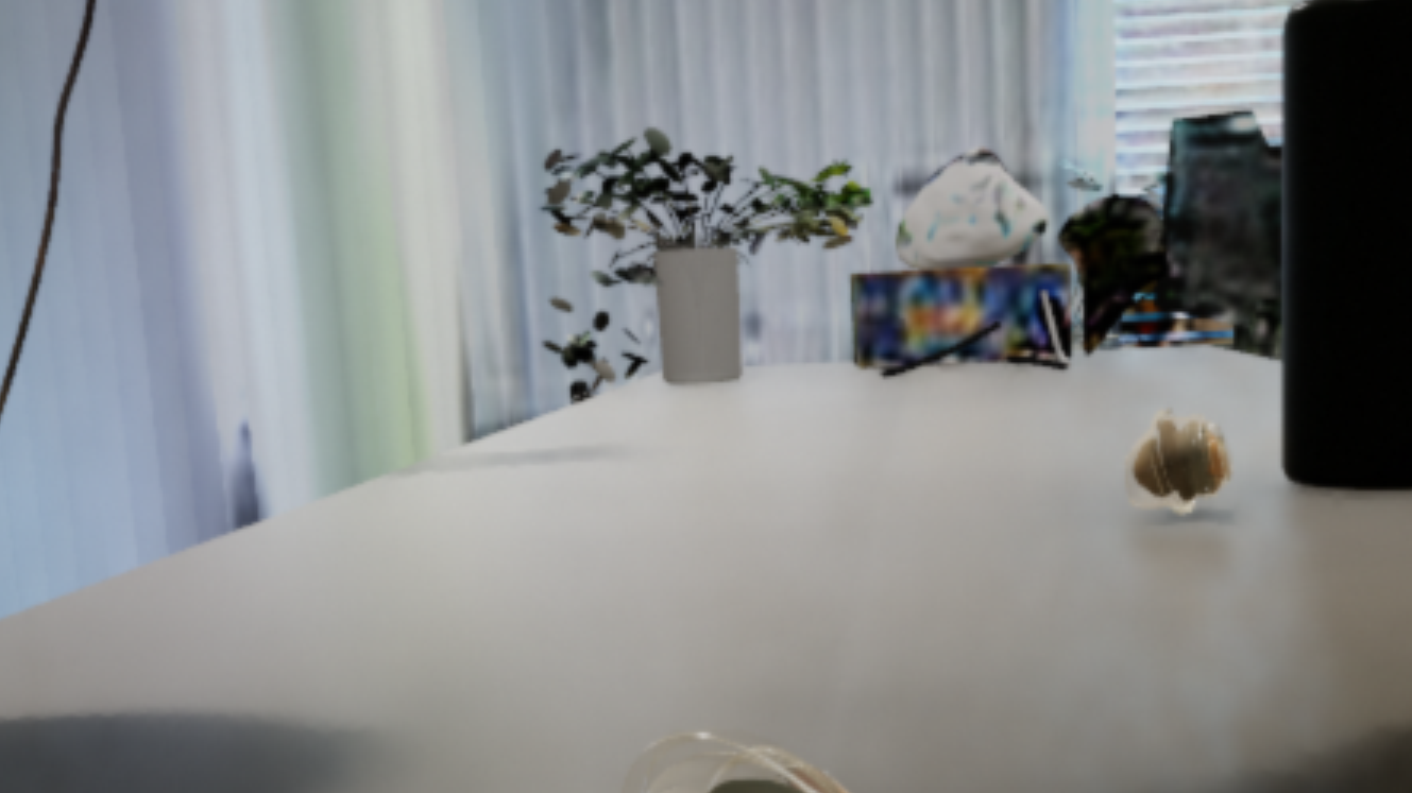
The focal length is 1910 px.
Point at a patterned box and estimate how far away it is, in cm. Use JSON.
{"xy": [929, 326], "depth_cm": 204.0}
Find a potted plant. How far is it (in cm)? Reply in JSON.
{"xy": [839, 218], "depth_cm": 189.3}
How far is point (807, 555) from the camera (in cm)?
66.0
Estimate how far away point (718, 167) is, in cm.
189.4
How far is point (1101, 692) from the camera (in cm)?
42.3
